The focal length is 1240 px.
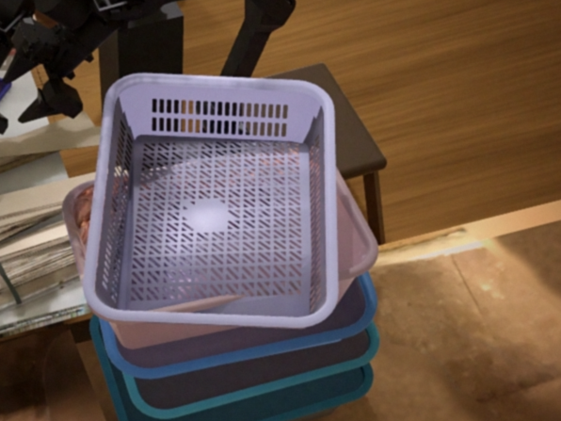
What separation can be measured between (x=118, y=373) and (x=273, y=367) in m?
0.28

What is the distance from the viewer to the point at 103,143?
1.80 metres

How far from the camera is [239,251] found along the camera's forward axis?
176.1 centimetres

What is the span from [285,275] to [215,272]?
10.3 cm

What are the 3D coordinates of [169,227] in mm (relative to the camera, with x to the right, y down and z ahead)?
(-161, 25, 1795)

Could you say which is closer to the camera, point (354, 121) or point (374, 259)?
point (374, 259)

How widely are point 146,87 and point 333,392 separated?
59.7 centimetres

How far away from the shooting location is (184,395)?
1.92 meters

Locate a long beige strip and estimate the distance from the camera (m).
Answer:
(30,147), 2.189 m

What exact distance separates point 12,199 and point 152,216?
1.316ft

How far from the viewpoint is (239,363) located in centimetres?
196.0

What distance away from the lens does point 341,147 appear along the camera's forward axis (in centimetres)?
256.9

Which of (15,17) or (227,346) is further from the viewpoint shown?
(15,17)

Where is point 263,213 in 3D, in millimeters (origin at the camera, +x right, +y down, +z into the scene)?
(-27, 4, 1885)

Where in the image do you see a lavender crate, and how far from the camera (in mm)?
(307, 107), 1902 mm

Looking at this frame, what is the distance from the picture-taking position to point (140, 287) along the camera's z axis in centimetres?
174.0

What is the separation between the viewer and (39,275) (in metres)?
2.04

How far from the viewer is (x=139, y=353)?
1851 millimetres

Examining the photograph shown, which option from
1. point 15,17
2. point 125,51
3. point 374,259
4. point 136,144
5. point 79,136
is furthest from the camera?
point 125,51
